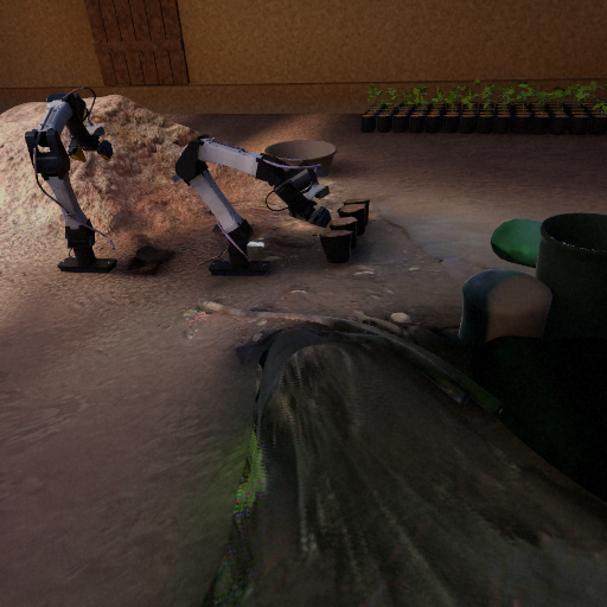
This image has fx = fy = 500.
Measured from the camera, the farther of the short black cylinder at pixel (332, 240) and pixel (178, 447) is the short black cylinder at pixel (332, 240).
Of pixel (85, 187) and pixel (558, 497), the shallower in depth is pixel (558, 497).
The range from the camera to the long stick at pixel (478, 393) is 96 cm.
